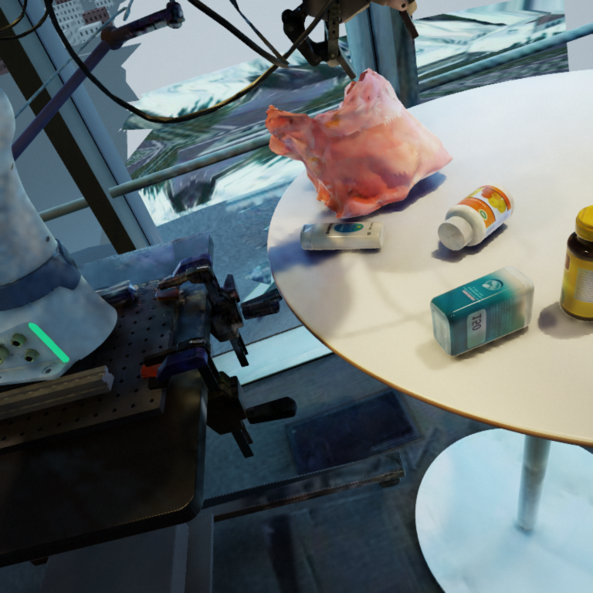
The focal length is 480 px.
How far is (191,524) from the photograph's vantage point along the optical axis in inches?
56.53

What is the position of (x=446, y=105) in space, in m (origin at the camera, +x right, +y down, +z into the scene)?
(0.315, -0.401, 1.007)

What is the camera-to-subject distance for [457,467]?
149.2cm

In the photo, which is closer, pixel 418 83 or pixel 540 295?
pixel 540 295

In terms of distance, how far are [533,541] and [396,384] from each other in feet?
3.69

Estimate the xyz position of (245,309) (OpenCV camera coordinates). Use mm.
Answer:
(-94, 23, 880)

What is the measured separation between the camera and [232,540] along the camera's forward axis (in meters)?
1.51

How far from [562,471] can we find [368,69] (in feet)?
4.23

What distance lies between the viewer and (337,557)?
1.39 m

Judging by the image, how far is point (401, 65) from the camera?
1.43 metres

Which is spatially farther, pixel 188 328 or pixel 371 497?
pixel 371 497

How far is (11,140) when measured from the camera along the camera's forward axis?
518 mm

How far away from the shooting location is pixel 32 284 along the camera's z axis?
2.016 ft

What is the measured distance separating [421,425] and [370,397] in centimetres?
22.2

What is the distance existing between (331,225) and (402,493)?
1.11 meters

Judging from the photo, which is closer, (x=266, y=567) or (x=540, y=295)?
(x=540, y=295)

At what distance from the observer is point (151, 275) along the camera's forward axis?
890 millimetres
